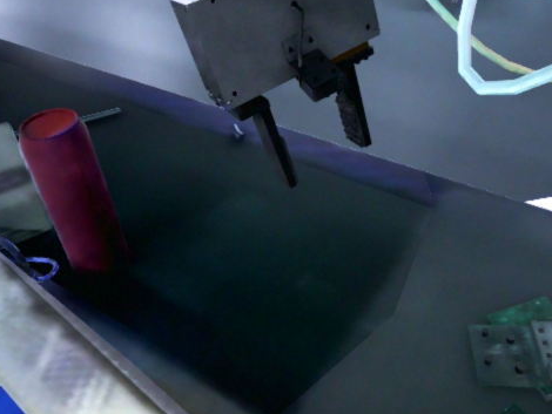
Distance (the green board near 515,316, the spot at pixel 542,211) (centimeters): 15.2
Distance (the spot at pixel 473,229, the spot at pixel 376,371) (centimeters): 19.3
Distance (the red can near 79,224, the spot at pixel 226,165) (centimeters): 21.7
